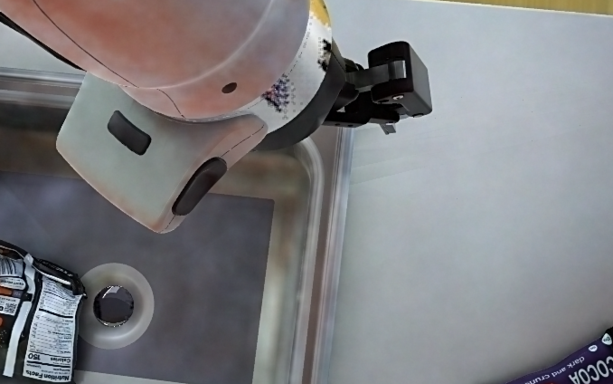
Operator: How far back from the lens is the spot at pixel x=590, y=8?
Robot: about 1.707 metres
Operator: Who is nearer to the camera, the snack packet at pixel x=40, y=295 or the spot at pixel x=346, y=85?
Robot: the spot at pixel x=346, y=85
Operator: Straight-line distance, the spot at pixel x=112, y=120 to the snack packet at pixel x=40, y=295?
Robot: about 0.561 metres
